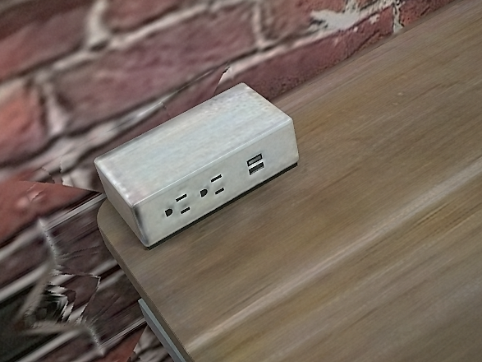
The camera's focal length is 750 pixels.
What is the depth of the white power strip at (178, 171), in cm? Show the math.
Physical size ≈ 14.5 cm
Opposite edges: (115, 208), (283, 112)
Size in pixels = sqrt((283 - 115)^2 + (208 - 112)^2) = 193 px
Depth = focal length * physical size / size in pixels = 750 * 14.5 / 193 = 56.3 cm
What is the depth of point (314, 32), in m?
0.653
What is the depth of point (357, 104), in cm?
63.4
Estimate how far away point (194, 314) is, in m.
0.497
